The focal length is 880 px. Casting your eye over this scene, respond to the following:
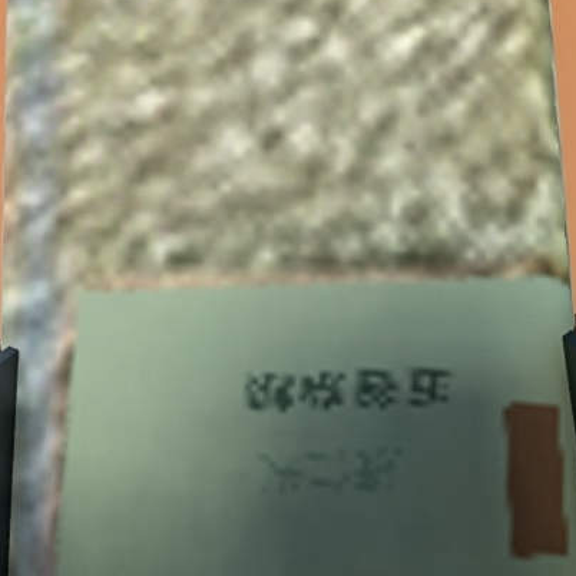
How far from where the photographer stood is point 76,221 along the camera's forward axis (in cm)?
12.9

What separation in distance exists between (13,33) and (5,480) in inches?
2.64

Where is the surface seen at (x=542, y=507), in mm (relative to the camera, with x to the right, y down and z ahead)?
(35, 30, 122)

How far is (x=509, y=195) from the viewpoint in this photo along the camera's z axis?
12.7 cm

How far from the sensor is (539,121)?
5.08 inches

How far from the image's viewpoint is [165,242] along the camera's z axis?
0.128 meters

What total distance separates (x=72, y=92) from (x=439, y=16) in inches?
2.24

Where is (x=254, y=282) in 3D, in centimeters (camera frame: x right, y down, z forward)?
(-0.5, -0.1, 12.7)

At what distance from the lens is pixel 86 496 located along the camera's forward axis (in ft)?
0.405

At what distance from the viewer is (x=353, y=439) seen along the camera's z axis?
0.124 m

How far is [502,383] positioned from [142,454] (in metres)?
0.051

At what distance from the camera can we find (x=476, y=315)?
0.125 meters

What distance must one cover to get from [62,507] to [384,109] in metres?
0.073

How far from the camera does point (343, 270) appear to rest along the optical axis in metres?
0.127

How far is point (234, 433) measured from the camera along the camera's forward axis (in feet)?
0.407

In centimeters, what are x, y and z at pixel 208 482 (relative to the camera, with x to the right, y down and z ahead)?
(-1.1, 2.7, 12.3)

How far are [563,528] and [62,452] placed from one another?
0.229 ft

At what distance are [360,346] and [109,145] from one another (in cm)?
4.8
